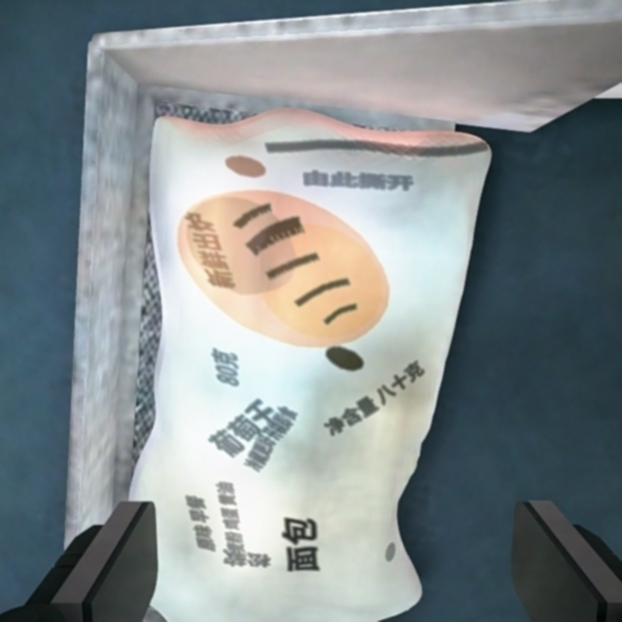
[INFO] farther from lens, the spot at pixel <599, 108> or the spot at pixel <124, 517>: The spot at pixel <599, 108>
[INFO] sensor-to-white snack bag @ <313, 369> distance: 164mm
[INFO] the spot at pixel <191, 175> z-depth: 168mm
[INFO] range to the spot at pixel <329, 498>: 169mm
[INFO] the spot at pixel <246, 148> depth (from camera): 166mm
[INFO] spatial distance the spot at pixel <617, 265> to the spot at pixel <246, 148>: 123mm
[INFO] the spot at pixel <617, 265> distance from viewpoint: 183mm
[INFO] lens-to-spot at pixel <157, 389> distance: 182mm
